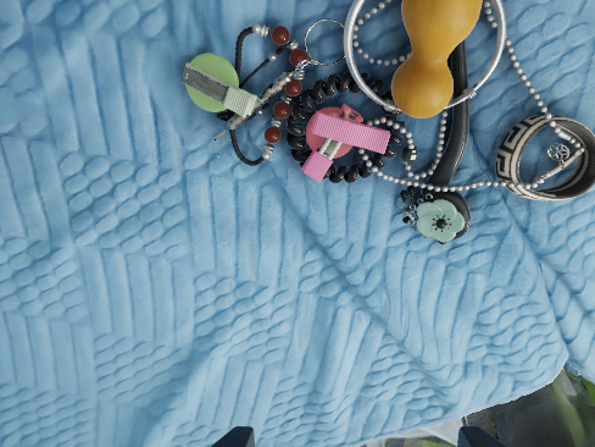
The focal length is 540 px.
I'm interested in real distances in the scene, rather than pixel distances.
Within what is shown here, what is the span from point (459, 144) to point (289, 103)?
80 mm

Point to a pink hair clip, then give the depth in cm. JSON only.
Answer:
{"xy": [352, 127], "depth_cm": 23.6}

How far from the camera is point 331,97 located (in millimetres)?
235

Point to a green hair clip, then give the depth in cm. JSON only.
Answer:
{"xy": [211, 94], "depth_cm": 23.4}

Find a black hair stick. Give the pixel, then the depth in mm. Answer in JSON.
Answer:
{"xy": [446, 225], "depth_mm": 262}

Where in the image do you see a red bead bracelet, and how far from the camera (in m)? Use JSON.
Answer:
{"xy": [296, 87], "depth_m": 0.235}

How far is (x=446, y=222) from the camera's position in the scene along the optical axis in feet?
0.858

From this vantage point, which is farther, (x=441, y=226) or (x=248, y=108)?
(x=441, y=226)

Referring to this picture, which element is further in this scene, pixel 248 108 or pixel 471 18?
pixel 248 108

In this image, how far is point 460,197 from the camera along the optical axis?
0.842 feet

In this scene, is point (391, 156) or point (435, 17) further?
point (391, 156)

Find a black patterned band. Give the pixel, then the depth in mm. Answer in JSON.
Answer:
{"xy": [585, 181], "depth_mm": 249}

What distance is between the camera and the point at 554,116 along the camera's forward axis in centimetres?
23.4

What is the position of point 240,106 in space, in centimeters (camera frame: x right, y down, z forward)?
(-2.4, -5.0, 23.1)

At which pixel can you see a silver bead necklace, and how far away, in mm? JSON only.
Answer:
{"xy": [411, 155], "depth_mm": 247}

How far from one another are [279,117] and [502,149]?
10.6 cm

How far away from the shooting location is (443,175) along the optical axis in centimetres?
25.2

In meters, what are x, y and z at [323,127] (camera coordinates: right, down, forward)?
(0.012, -0.043, 0.237)

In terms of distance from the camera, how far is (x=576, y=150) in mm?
248

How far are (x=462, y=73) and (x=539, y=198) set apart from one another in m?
0.075

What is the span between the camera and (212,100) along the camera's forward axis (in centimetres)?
24.0

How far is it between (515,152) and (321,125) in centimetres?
9.1

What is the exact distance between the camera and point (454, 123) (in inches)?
9.43
